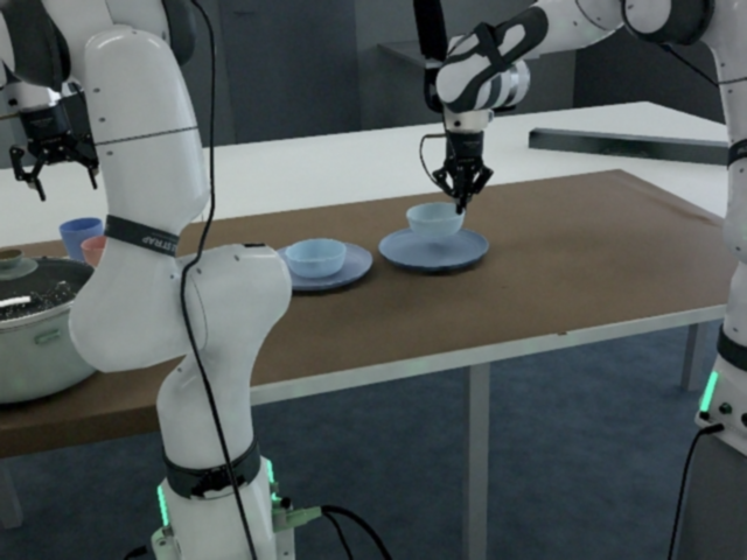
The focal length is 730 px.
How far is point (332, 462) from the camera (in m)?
2.088
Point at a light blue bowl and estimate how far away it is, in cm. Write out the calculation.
Position in the image: (316, 265)
Edge pixels: (287, 258), (344, 258)
Size in pixels = 344 - 287 = 57 px
True size ≈ 11.1 cm
Depth = focal length · true size / size in pixels = 730 · 11.1 / 57 = 142.2 cm
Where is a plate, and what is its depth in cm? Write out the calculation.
Position in the image: (407, 247)
Edge pixels: (379, 249), (487, 249)
Size in pixels = 487 - 379 = 108 px
True size ≈ 22.4 cm
Depth = focal length · true size / size in pixels = 730 · 22.4 / 108 = 151.4 cm
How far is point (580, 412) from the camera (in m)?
2.250
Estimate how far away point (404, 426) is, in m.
2.228
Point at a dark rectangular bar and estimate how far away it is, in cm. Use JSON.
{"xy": [602, 146], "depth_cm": 213.4}
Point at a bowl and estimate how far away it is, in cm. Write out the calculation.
Position in the image: (432, 217)
Edge pixels: (408, 220), (463, 220)
Size in pixels = 463 - 408 = 55 px
True size ≈ 11.1 cm
Depth = focal length · true size / size in pixels = 730 · 11.1 / 55 = 147.3 cm
